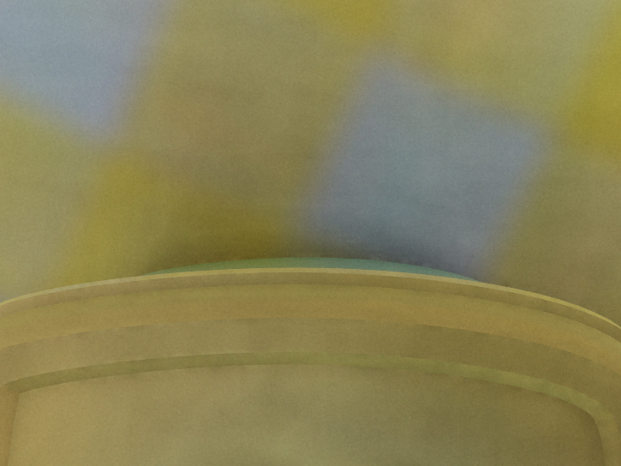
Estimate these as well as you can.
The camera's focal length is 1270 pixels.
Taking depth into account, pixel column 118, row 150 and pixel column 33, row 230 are 16 mm apart.
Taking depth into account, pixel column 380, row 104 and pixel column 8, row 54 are 50 mm apart.
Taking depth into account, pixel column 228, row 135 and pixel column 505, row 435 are 75 mm apart.
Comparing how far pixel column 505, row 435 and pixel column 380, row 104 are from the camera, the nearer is pixel column 505, row 435.
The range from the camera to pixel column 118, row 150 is 174 mm.
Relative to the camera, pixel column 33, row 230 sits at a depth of 176 mm.
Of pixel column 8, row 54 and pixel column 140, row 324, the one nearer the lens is pixel column 140, row 324.
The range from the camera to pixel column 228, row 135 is 173 mm.
